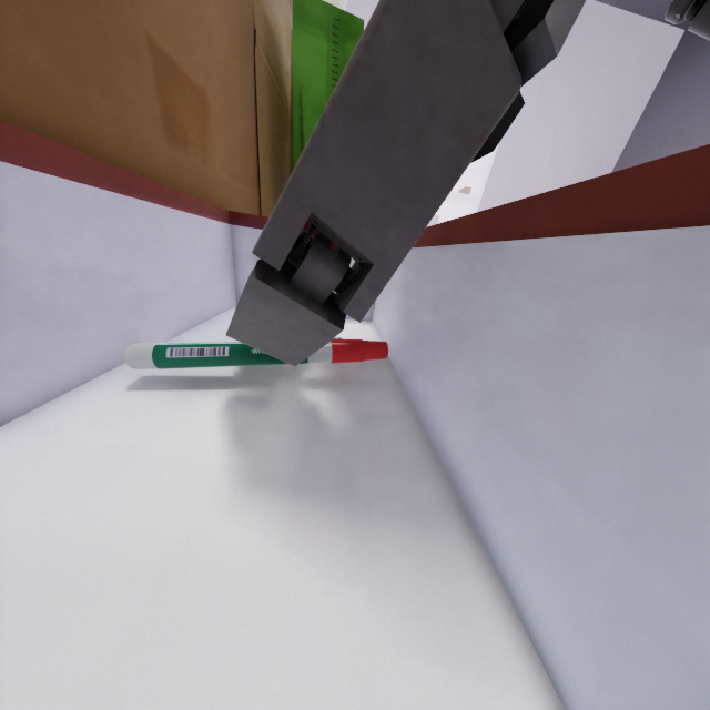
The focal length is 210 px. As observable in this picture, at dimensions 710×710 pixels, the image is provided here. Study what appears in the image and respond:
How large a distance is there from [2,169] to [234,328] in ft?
0.30

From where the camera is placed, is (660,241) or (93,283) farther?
(93,283)

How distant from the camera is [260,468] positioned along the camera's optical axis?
0.08m

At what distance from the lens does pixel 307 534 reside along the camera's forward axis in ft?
0.21

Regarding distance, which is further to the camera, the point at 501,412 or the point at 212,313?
the point at 212,313

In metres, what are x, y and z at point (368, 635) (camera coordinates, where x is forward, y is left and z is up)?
(0.048, -0.003, -0.063)

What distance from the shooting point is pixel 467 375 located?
0.275 ft

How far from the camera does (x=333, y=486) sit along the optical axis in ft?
0.25

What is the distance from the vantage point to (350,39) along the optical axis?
0.28 metres

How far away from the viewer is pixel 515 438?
0.06 m

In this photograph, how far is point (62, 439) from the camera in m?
0.08

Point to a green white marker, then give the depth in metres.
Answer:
(191,358), 0.109 metres

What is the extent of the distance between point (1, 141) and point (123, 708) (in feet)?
0.53

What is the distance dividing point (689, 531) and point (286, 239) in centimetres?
9.1

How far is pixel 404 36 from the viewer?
0.04 m

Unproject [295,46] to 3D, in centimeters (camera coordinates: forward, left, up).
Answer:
(27.1, 7.6, 39.6)

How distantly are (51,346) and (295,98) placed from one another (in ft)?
1.35

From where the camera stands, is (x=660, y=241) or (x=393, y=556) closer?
(x=660, y=241)
